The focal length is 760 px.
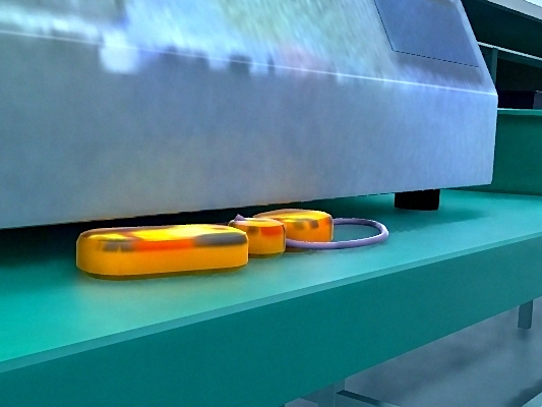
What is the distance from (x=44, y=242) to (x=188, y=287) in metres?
0.086

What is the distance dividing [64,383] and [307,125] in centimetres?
17.2

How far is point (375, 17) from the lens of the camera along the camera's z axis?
358 millimetres

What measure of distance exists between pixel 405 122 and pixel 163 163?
154 millimetres

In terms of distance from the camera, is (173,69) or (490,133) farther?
(490,133)

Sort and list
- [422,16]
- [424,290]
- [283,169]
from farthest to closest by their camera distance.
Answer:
[422,16] → [283,169] → [424,290]

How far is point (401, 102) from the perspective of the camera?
354mm

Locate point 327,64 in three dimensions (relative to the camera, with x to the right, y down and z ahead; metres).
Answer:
(0.023, -0.056, 0.310)

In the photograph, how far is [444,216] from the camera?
1.338 feet

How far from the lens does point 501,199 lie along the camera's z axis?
518 mm

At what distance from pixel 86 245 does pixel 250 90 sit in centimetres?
8.8

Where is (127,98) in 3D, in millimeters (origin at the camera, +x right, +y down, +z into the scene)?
(-43, -32, 229)

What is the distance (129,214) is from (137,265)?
0.080ft

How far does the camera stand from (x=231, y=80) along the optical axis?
26.4cm

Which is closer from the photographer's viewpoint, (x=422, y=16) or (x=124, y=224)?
(x=124, y=224)

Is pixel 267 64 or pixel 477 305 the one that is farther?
pixel 477 305

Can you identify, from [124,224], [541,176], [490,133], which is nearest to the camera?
[124,224]

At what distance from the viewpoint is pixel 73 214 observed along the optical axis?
218 mm

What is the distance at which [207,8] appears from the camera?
0.264m

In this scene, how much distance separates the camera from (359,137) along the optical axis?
1.082 ft

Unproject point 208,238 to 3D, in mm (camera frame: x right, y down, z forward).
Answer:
(-19, 10, 228)

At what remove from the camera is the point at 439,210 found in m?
0.437

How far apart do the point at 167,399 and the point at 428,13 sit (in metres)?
0.294
